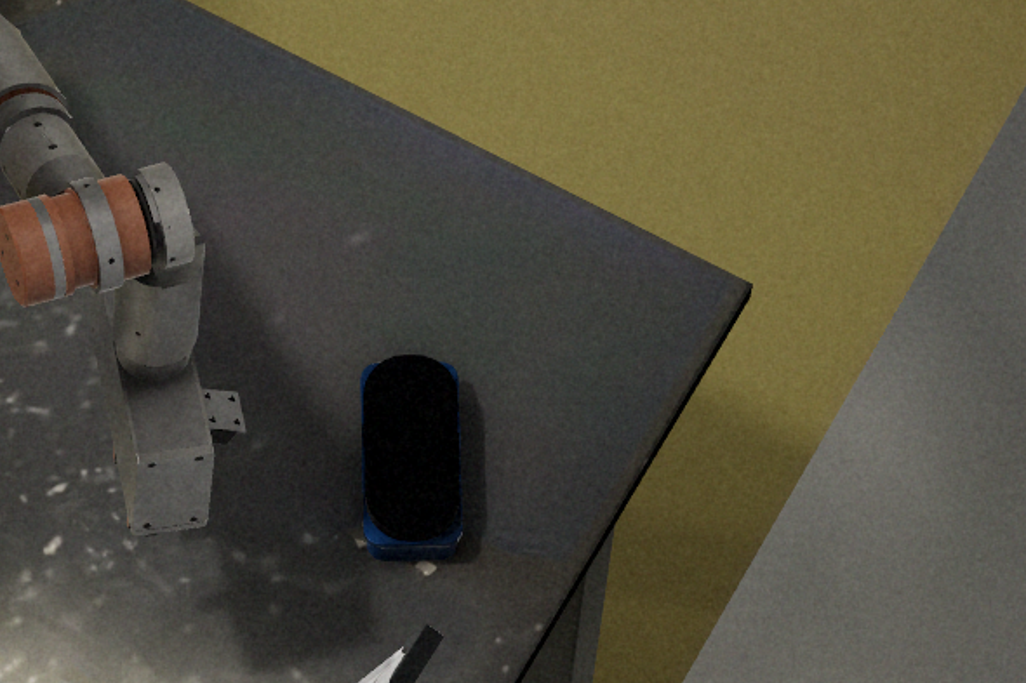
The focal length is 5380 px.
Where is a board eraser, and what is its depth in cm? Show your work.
Pixel: (406, 471)
Endpoints: (409, 354), (413, 561)
Size in the image = √((413 - 409)² + (561 - 354)²) = 207 px
Physical size ≈ 12.6 cm
Depth = focal length · physical size / size in the image = 5380 · 12.6 / 207 = 327.5 cm
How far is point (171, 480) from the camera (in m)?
3.017
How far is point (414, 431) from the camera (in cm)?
327.9
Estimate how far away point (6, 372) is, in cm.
333.9
